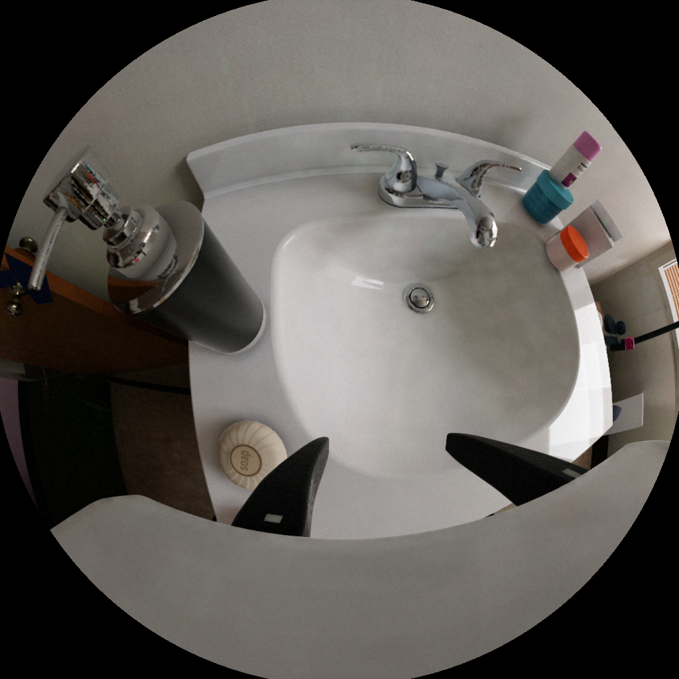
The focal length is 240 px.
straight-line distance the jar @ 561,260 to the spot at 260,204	42.4cm.
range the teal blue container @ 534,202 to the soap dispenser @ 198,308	45.1cm.
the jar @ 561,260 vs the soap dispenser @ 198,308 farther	The jar.
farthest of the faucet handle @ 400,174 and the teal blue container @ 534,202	The teal blue container.
